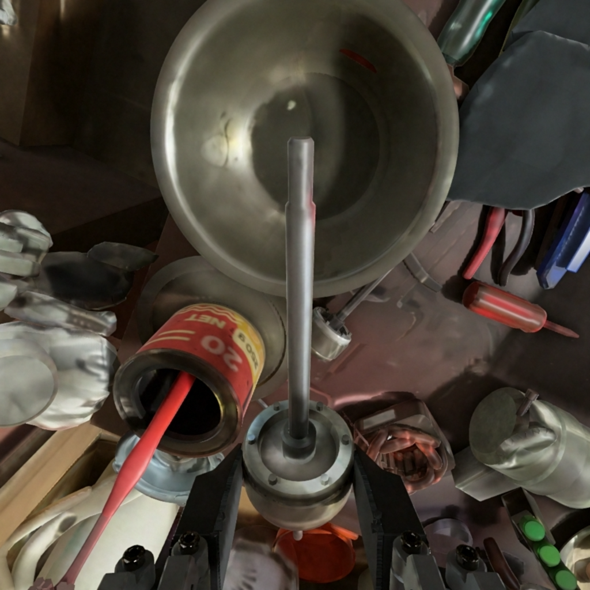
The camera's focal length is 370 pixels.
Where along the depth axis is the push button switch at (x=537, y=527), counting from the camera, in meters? about 0.334 meters
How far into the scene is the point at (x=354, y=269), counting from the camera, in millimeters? about 247 millimeters
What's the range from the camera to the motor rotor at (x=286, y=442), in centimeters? about 14.2 centimeters
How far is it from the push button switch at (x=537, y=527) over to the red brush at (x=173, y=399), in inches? about 13.3 inches
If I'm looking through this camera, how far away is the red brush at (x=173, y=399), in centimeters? about 25.9 centimeters
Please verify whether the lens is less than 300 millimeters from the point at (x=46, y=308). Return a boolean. true
